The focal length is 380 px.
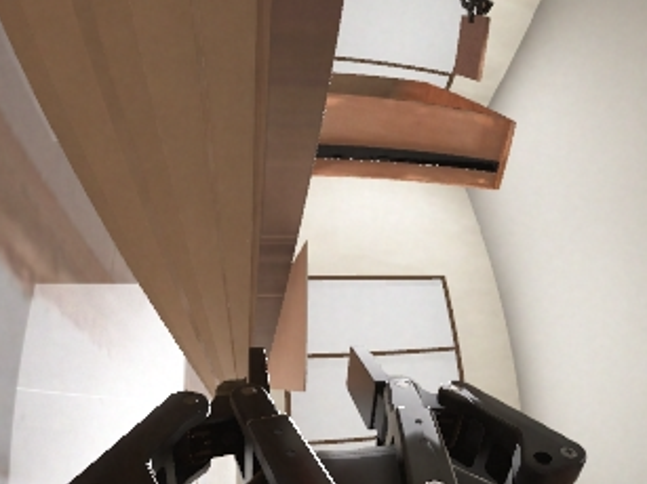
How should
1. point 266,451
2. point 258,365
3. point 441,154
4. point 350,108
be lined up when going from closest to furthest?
point 266,451
point 258,365
point 350,108
point 441,154

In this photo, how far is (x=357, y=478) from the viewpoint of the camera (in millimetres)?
77

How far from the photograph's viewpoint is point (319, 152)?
783mm

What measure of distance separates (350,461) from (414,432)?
18mm

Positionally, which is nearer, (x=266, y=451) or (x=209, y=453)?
(x=266, y=451)

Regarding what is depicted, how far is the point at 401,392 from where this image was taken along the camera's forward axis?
0.382ft

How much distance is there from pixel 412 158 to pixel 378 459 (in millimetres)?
800

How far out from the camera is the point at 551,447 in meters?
0.08

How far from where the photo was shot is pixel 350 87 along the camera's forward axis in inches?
47.12

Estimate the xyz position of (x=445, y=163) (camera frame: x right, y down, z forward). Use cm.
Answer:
(28.8, -18.4, 84.4)

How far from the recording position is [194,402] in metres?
0.10

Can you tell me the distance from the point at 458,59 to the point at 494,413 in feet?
4.46

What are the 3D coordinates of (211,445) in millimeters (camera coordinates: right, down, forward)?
(-32, 63, 101)

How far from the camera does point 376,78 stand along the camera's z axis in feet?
3.92

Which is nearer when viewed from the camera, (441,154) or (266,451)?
(266,451)

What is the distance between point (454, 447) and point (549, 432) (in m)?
0.04

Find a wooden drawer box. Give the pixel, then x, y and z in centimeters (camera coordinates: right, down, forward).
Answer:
(363, 114), at (9.1, -26.6, 76.6)

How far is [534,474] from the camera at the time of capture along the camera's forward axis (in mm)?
75
